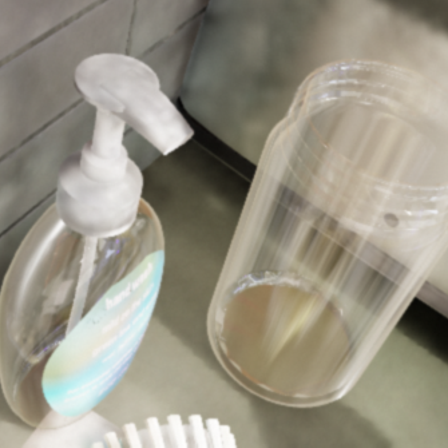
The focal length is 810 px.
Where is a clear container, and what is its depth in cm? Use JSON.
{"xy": [356, 145], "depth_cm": 35.7}
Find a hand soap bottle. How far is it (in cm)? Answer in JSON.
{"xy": [68, 357], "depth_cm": 29.4}
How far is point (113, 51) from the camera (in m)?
0.354
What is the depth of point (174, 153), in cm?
48.4
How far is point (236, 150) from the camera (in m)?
0.430
